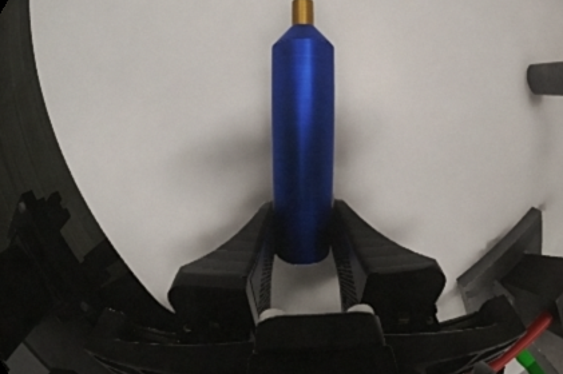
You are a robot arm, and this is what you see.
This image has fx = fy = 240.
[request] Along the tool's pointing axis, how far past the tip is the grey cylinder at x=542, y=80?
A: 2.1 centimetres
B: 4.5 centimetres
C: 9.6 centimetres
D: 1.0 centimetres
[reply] A
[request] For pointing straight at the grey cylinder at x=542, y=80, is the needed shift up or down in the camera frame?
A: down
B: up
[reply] B
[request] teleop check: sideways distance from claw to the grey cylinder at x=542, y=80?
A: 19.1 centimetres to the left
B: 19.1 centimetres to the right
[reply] B
